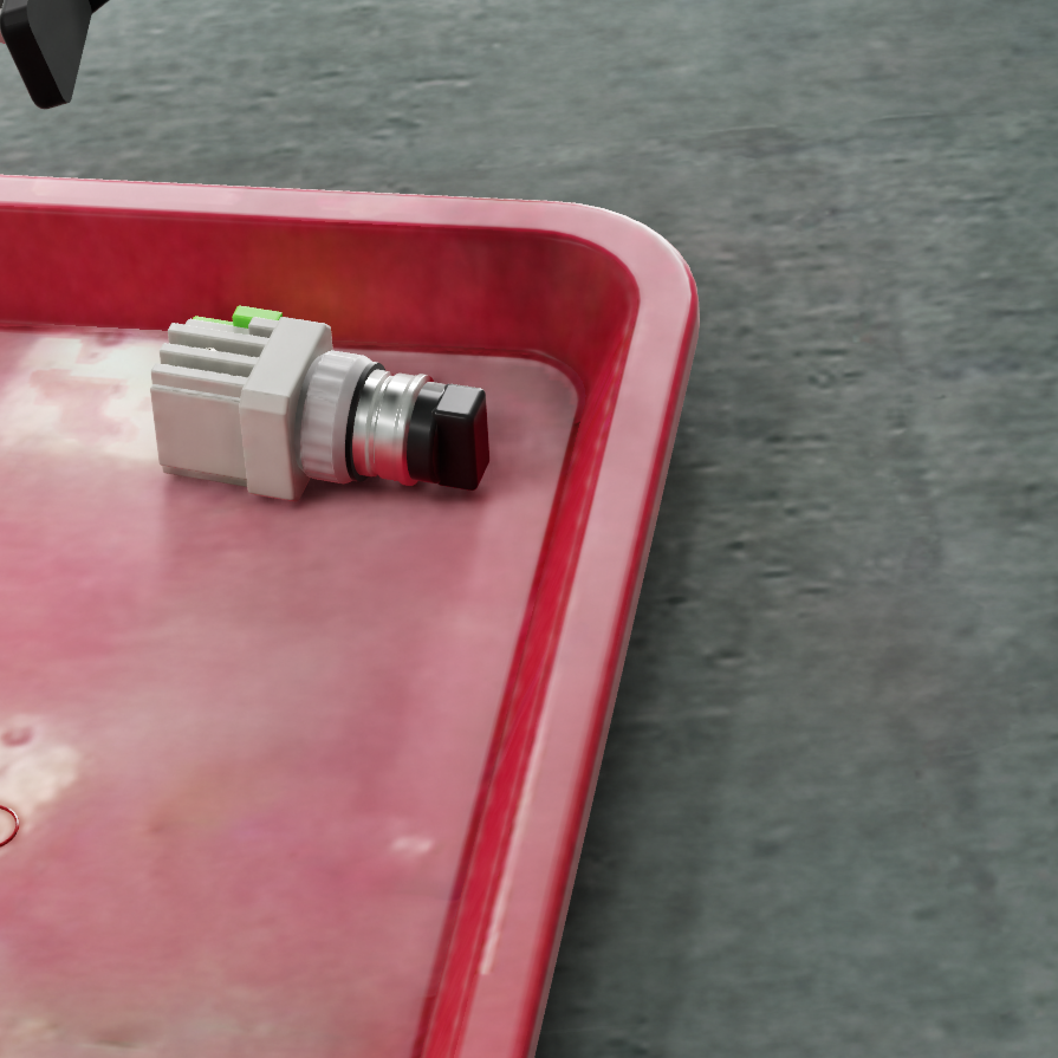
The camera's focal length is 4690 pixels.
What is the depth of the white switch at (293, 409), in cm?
101.1
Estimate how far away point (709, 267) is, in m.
1.080
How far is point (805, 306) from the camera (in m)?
1.065
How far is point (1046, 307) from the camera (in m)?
1.057
